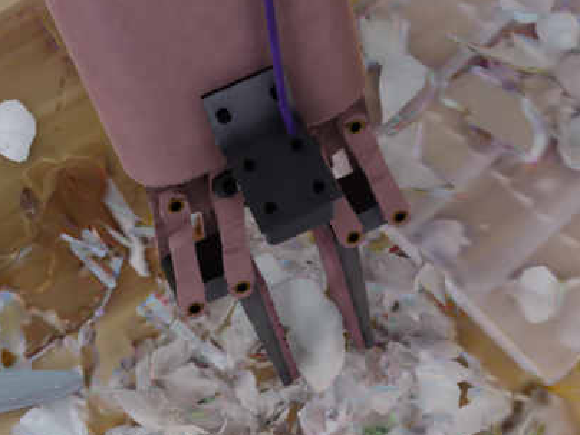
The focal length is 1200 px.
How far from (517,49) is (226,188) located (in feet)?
0.711

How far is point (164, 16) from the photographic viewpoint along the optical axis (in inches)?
13.50

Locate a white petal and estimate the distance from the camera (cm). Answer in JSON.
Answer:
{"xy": [310, 336], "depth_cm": 48.1}

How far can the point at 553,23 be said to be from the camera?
55.7 centimetres

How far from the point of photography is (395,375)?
51.0 cm

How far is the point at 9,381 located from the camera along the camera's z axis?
0.522 metres

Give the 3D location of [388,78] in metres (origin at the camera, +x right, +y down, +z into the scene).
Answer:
(0.045, -0.064, 0.555)

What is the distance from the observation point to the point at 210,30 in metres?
0.351

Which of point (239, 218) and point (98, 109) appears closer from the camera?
point (98, 109)

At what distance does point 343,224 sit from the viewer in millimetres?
425

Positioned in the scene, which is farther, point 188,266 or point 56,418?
point 56,418

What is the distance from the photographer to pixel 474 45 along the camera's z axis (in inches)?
21.86

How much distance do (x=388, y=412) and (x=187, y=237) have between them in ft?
0.457

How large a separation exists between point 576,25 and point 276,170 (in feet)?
0.800

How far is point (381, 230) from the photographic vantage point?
529 millimetres

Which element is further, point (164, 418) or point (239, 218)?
point (164, 418)

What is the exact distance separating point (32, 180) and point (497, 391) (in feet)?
0.762

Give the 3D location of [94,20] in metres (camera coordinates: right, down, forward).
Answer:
(-0.055, -0.056, 0.337)
